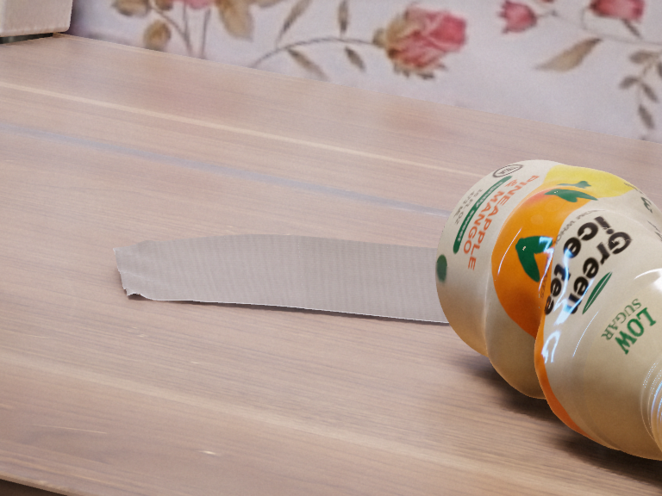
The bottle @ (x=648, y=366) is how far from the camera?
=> around 96.0 cm
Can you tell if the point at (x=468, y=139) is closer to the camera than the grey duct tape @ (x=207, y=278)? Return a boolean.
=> false
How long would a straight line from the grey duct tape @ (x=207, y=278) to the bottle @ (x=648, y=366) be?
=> around 23.2 cm
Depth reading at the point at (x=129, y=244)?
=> around 121.7 cm
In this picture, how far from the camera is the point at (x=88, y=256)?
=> around 118.8 cm
